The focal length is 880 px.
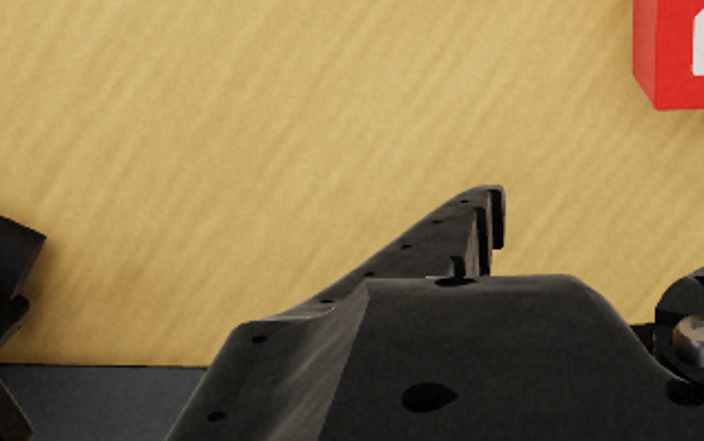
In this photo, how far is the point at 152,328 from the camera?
24.1 cm

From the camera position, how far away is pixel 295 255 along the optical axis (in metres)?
0.228

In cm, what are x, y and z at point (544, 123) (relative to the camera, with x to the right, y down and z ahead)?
(4.6, -2.3, 20.5)

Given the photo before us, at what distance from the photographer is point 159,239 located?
23.1cm

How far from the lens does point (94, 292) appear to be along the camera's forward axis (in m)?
0.239

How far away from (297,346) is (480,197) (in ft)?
0.202

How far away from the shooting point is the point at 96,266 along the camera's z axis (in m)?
0.236

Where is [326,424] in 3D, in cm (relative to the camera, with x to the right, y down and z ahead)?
(-0.1, 1.5, 7.2)

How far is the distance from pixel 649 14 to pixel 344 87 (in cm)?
7.4

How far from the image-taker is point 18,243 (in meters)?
0.228

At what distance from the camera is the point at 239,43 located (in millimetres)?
208

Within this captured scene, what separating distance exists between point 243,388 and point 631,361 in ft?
0.126

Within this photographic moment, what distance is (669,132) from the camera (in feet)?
0.663

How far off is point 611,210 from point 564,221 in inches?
0.47
